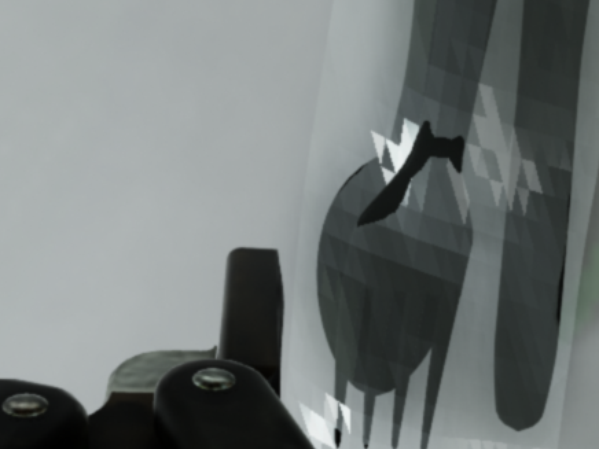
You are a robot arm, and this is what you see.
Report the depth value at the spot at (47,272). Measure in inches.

Estimated at 9.5 inches.

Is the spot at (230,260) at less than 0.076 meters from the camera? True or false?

false

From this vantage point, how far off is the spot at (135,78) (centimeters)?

Roughly 22.9 centimeters from the viewpoint.

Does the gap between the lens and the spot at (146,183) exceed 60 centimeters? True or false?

false

